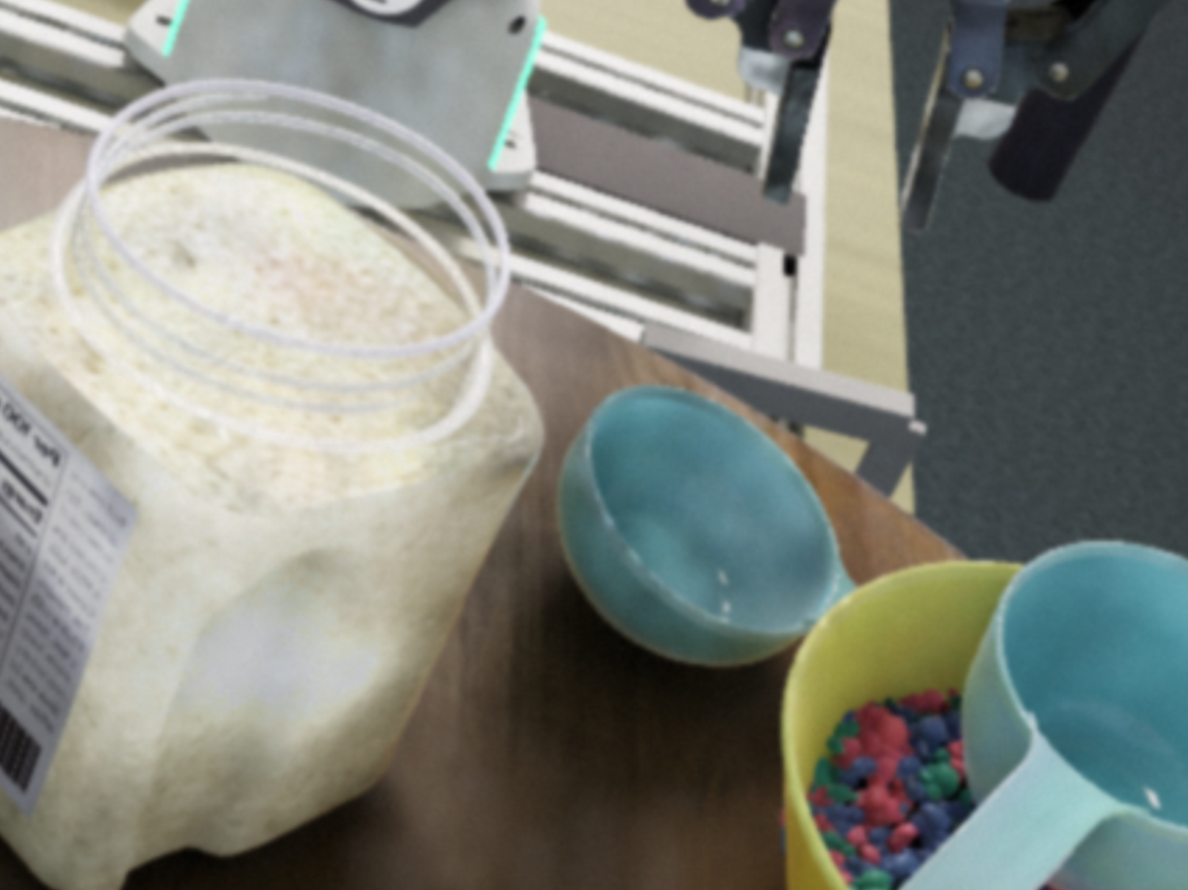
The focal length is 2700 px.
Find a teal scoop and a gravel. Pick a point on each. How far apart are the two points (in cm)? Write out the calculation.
Teal scoop: at (1183, 715), depth: about 70.4 cm
Gravel: at (916, 751), depth: about 68.7 cm
Offset in the image plane: about 7.1 cm
Depth offset = 70.4 - 68.7 = 1.7 cm
Distance = sqrt(offset in the image plane^2 + depth offset^2) = sqrt(7.1^2 + 1.7^2) = 7.3 cm
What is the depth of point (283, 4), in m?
1.120
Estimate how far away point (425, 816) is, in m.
0.649
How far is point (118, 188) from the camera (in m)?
0.580
